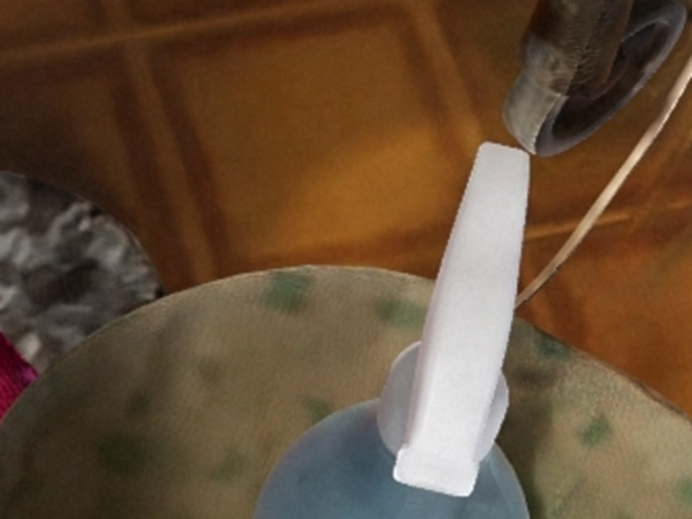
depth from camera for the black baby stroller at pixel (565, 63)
5.8 ft
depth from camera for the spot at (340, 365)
3.0 ft
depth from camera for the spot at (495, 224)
2.4 ft
